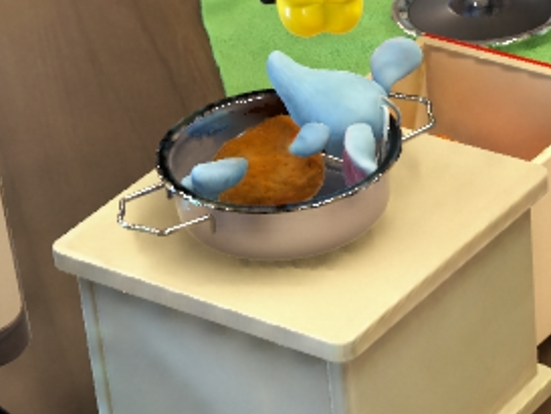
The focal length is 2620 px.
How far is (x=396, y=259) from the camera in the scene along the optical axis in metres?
1.025

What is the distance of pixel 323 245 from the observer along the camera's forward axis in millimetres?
1024

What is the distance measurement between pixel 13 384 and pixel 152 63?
0.301 meters

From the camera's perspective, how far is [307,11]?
1133mm

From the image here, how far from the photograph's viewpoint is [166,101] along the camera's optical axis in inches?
54.76

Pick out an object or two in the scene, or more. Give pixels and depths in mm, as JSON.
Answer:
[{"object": "silver pot lid", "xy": [479, 11], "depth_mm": 1415}, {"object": "plush toy", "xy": [281, 160], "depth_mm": 1036}, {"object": "yellow toy bell pepper", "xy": [334, 1], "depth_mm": 1132}]

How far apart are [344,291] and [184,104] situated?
39.5 cm

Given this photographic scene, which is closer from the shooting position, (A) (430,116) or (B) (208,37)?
(A) (430,116)

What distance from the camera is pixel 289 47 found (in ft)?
4.668

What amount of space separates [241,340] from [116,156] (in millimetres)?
340

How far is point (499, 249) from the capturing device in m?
1.068

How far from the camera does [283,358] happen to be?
1013mm

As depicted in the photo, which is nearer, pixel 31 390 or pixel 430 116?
pixel 430 116

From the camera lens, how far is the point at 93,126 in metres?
1.377

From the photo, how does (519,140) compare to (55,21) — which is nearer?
(519,140)

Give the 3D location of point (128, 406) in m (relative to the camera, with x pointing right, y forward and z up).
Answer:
(-0.061, 1.089, -0.083)

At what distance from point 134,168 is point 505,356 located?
303 mm

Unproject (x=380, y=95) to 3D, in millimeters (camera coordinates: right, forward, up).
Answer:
(42, 1046, 44)
